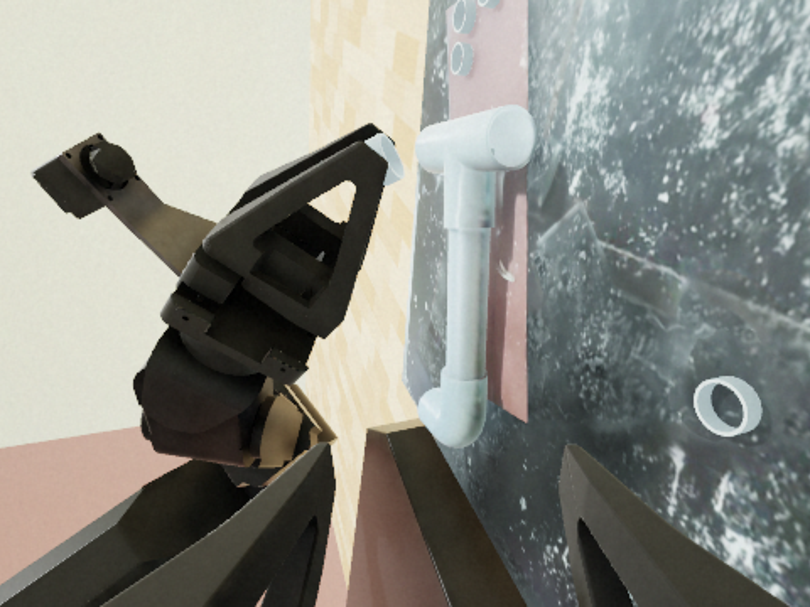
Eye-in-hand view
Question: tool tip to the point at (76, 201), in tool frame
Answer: It needs 16.2 cm left, 3.0 cm up and 12.2 cm forward.

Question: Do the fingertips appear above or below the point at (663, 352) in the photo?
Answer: The fingertips appear below the point at (663, 352) in the photo.

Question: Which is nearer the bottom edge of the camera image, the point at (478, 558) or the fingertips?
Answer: The point at (478, 558) is nearer the bottom of the camera image than the fingertips.

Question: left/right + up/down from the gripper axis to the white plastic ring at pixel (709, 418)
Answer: The sideways and vertical offset from the gripper's axis to the white plastic ring at pixel (709, 418) is 9.8 cm right and 3.5 cm down.

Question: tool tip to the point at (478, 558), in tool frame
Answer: It needs 2.7 cm right, 28.8 cm down and 17.9 cm forward.

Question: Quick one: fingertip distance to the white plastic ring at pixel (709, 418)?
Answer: The fingertips are 11.9 cm from the white plastic ring at pixel (709, 418).

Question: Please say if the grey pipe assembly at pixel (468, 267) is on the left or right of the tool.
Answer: My answer: right.

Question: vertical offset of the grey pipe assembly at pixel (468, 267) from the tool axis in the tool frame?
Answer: The up/down move of the end effector in its own frame that lines it up with the grey pipe assembly at pixel (468, 267) is 3.2 cm down.

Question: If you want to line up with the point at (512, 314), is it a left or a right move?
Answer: From what I can see, right.

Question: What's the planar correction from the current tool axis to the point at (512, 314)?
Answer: In gripper coordinates, pointing the fingers straight at the point at (512, 314) calls for a shift of 4.2 cm right and 5.8 cm down.

